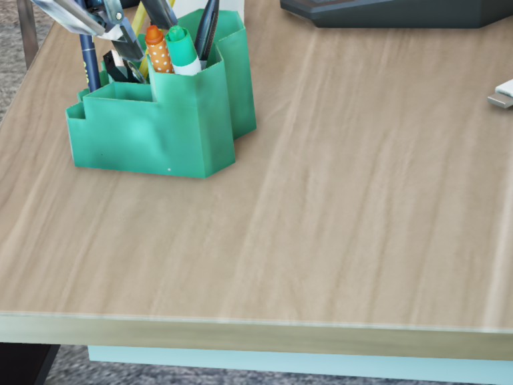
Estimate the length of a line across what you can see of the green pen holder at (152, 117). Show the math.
True span: about 14.1 cm
Edge pixels: (64, 110), (252, 89)
Apparent span = sqrt((252 - 64)^2 + (110 - 89)^2) = 189 px
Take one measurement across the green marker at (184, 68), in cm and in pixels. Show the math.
True span: about 1.9 cm
Edge pixels: (175, 72), (200, 63)
Apparent span = sqrt((200 - 175)^2 + (72 - 63)^2) = 27 px
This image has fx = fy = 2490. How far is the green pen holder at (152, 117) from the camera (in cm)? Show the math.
Depth = focal length * true span / apparent span = 2490 * 14.1 / 189 = 185.8 cm
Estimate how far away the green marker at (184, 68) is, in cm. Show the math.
Depth = focal length * true span / apparent span = 2490 * 1.9 / 27 = 175.2 cm
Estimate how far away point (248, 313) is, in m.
1.674
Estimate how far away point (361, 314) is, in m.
1.659
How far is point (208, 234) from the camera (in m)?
1.765
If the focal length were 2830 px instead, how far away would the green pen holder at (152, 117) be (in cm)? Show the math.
Depth = focal length * true span / apparent span = 2830 * 14.1 / 189 = 211.1 cm
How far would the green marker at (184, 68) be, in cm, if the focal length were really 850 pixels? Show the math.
Depth = focal length * true span / apparent span = 850 * 1.9 / 27 = 59.8 cm
